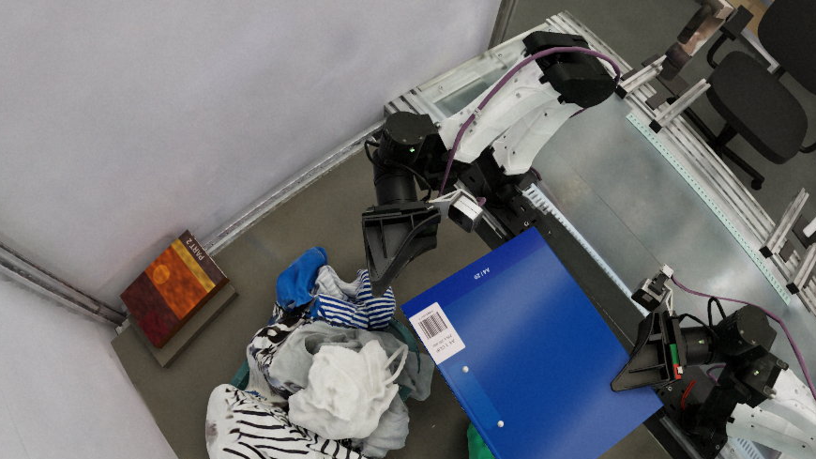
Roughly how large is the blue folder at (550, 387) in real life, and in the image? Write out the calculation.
Physical span ~ 31.3 cm
Edge pixels: (468, 264), (596, 457)
Span in pixels = sqrt((596 - 468)**2 + (457 - 264)**2) = 232 px
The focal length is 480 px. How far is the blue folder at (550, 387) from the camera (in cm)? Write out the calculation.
Distance from the camera = focal length * physical span / span in pixels = 480 * 31.3 / 232 = 64.8 cm
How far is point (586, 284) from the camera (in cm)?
95.2
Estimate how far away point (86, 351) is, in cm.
63.9
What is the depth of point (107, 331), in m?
0.78
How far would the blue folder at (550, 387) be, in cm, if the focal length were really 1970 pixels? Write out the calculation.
Distance from the camera = focal length * physical span / span in pixels = 1970 * 31.3 / 232 = 265.8 cm
